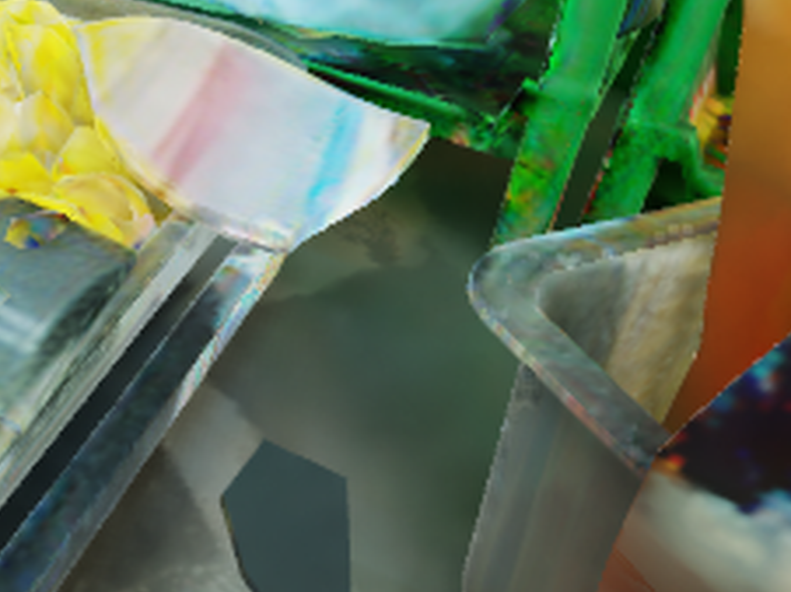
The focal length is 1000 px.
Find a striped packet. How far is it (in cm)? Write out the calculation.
Position in the image: (232, 166)
Edges: (84, 74), (371, 199)
Size in the image = √((371 − 84)² + (199 − 74)²) = 313 px
Actual size ≈ 7.5 cm
Depth = focal length × actual size ÷ size in the image = 1000 × 7.5 ÷ 313 = 24.0 cm
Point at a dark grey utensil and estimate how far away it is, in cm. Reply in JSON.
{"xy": [288, 565], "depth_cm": 10.7}
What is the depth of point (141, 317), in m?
0.267
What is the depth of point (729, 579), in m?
0.130
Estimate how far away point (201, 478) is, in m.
0.271
